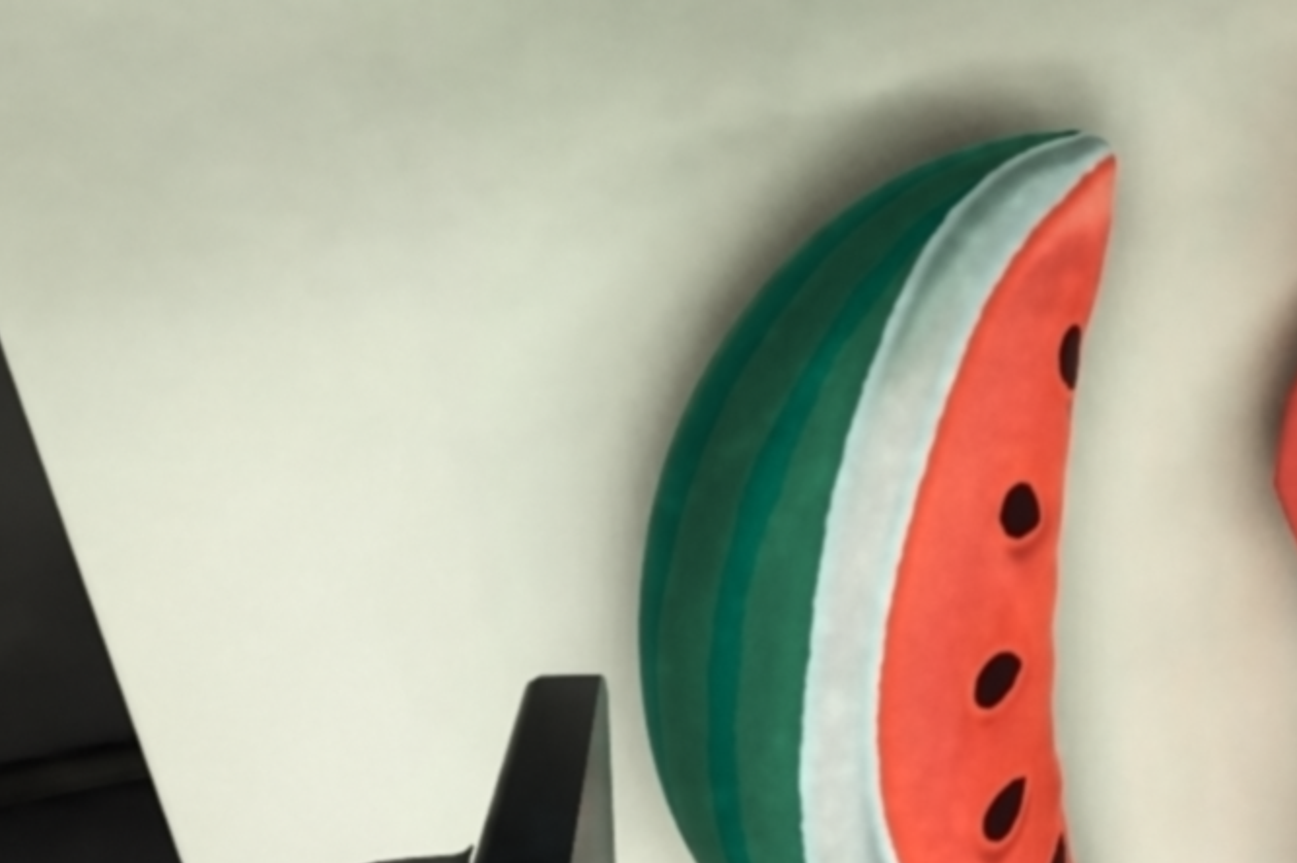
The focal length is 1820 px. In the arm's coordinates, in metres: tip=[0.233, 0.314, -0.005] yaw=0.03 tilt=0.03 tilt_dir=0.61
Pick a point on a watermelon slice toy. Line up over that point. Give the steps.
Watermelon slice toy: pixel (955, 337)
Spot straight below the gripper: (993, 518)
Error right in the image: about -0.004 m
Error up in the image: about 0.023 m
Image right, in the arm's axes = (cos(yaw), sin(yaw)) = (cos(0.03), sin(0.03)) = (1.000, 0.030)
Image up, in the arm's axes = (-sin(yaw), cos(yaw)) = (-0.030, 1.000)
Move = error right * image right + error up * image up = -0.004 * (1.000, 0.030) + 0.023 * (-0.030, 1.000) = (-0.005, 0.023) m
New position = tip + move = (0.233, 0.314) + (-0.005, 0.023) = (0.228, 0.337) m
Length of the move = sqrt((-0.005)^2 + 0.023^2) = 0.024 m
Already lined up (within 0.02 m)? 0.024 >= 0.02, so no
